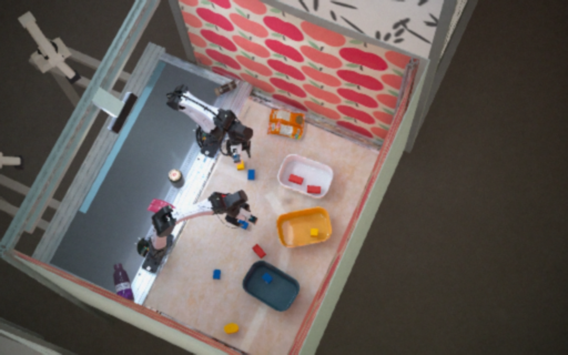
How far apart, point to point, are the orange snack bag at 277,127 and the dark blue container at 281,297?
About 0.82 m
What depth would a depth sensor at the camera report for the orange snack bag at 277,127?
About 4.21 m
Give the depth of point 46,183 relative to the camera.
About 3.15 m
How far does the yellow container at 298,227 sit from the white container at 294,165?
About 0.30 m
